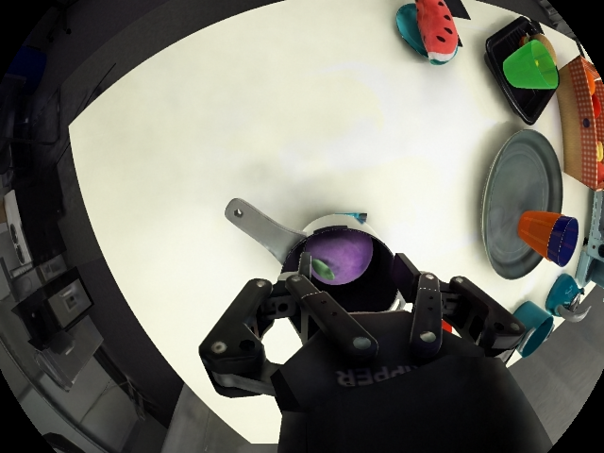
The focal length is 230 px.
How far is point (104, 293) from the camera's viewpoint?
1.23m

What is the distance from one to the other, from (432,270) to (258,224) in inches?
10.24

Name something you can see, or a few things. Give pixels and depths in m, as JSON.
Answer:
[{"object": "orange cup", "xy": [540, 228], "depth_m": 0.215}, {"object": "toy watermelon slice", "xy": [442, 39], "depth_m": 0.167}, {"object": "blue cup", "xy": [562, 226], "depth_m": 0.172}, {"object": "gray plate", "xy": [531, 189], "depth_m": 0.257}, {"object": "green cup", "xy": [513, 75], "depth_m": 0.190}]

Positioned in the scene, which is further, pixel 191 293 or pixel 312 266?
pixel 191 293

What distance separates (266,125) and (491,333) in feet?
0.89

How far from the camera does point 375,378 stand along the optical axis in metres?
0.06

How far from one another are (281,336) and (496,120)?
1.568ft

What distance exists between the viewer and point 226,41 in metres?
0.21

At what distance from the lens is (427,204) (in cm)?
27.3

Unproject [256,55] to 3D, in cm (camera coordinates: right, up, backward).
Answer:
(-5.6, 20.8, -22.2)

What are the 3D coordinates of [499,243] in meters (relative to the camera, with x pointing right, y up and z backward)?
(0.329, -0.029, -0.282)

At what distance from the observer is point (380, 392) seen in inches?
1.44

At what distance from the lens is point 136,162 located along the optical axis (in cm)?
25.5

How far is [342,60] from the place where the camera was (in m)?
0.23

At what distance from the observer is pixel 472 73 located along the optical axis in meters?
0.22

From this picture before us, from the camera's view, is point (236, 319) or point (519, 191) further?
point (519, 191)

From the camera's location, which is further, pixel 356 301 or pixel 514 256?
pixel 514 256

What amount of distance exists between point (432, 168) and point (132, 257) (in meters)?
0.46
